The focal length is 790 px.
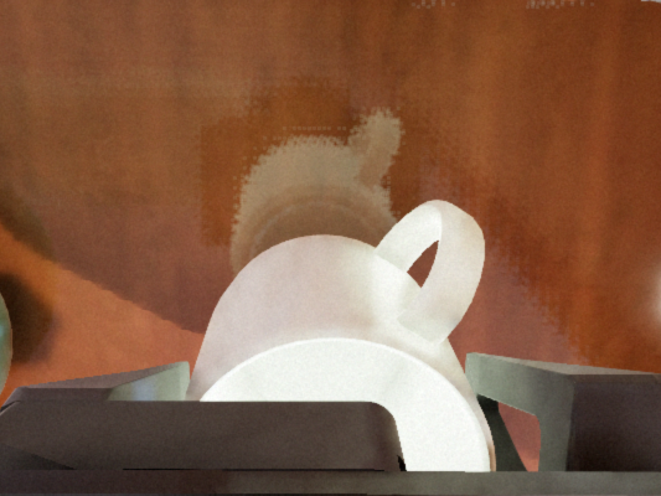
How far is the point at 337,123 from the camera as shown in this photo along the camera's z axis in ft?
0.915

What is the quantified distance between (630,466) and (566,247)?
160 millimetres

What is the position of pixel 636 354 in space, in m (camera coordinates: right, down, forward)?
(0.119, 0.041, 0.311)

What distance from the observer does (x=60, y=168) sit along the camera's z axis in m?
0.280

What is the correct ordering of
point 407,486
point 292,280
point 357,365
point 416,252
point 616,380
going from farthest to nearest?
point 357,365 → point 416,252 → point 292,280 → point 616,380 → point 407,486

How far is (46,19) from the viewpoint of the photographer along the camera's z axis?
10.39 inches

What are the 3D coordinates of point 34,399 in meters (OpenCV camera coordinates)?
(-0.052, 0.027, 0.137)

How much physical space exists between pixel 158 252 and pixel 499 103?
0.441 feet

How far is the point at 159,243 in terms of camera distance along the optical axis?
290mm

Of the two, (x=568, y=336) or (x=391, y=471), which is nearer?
(x=391, y=471)

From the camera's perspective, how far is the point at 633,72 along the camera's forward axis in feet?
0.911

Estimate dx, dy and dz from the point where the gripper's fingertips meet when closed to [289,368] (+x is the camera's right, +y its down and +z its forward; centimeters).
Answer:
(-1.3, 0.4, 4.6)

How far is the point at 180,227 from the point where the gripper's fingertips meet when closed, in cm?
9.8

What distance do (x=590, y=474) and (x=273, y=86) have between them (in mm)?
189

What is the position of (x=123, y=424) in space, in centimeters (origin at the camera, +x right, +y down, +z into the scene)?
(-3.5, 3.0, 13.3)

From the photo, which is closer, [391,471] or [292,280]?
[391,471]

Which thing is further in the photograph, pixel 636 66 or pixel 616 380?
pixel 636 66

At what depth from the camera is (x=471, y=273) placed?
184 mm

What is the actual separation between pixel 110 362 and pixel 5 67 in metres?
0.116

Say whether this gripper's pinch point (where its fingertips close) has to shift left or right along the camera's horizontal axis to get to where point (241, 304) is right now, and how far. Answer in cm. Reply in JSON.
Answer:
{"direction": "left", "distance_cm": 2.3}

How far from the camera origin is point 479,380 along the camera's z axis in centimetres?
20.1

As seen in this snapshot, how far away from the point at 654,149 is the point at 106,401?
224 mm

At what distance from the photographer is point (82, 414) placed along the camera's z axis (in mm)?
134

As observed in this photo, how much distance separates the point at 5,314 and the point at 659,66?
246 mm

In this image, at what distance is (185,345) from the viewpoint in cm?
30.3

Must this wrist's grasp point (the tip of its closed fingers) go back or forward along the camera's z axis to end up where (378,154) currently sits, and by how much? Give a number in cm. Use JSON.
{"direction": "forward", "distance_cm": 6.4}

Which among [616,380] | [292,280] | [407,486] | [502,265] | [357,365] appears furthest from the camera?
[502,265]
